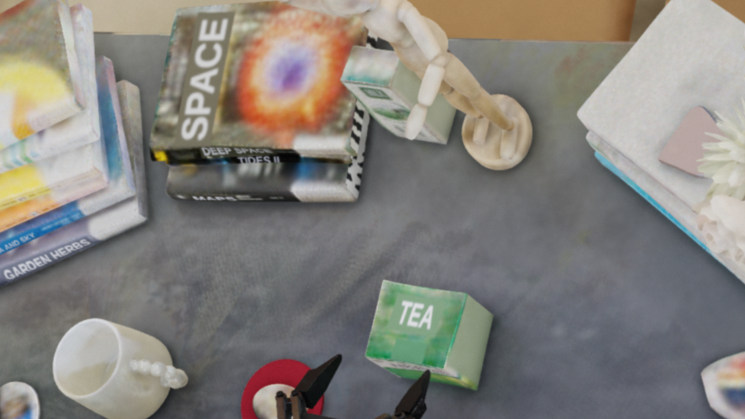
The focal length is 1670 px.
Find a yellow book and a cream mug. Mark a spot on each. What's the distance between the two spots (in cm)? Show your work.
Yellow book: pixel (20, 88), depth ~ 171.8 cm
Cream mug: pixel (126, 358), depth ~ 160.2 cm
Offset in the image plane ~ 30.5 cm
Depth offset = 171.8 - 160.2 = 11.6 cm
Total distance = sqrt(offset in the image plane**2 + depth offset**2) = sqrt(30.5**2 + 11.6**2) = 32.6 cm
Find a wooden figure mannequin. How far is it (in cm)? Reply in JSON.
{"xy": [378, 7], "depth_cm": 134.6}
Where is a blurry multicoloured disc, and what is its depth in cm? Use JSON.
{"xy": [12, 402], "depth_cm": 174.1}
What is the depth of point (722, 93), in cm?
141.4
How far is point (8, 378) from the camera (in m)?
1.760
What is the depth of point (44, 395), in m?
1.733
